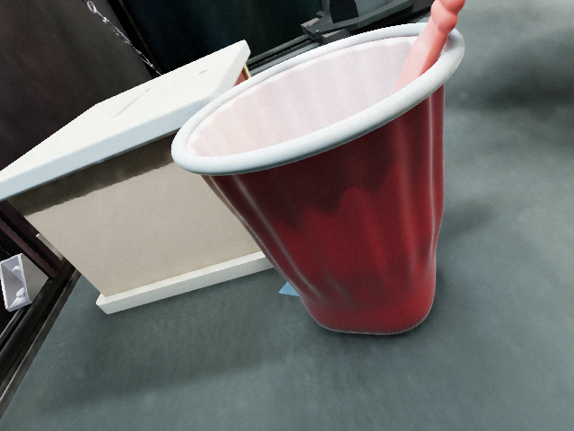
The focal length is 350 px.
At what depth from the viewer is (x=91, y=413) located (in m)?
0.190

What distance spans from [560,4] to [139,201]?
0.497 m

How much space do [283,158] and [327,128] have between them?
0.50 inches

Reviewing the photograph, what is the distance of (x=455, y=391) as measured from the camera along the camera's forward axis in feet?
0.433

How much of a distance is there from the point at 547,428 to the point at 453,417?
0.091ft

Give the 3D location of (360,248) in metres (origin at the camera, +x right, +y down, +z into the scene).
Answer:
(0.024, 0.011, 0.116)

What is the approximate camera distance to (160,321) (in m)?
0.229

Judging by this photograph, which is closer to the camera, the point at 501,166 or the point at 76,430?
the point at 76,430

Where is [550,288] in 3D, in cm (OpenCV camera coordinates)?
(11.1, 3.1, 14.9)

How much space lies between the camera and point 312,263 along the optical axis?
125 millimetres

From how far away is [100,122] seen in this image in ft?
0.717

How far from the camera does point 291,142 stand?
0.087m

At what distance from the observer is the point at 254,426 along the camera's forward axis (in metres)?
0.151

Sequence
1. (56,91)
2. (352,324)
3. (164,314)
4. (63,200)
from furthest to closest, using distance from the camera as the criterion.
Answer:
(56,91) > (164,314) > (63,200) > (352,324)

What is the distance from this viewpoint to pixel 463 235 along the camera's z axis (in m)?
0.189

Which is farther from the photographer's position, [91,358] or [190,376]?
[91,358]

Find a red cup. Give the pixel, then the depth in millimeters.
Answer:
[308, 151], 86 millimeters

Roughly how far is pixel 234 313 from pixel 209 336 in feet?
0.060
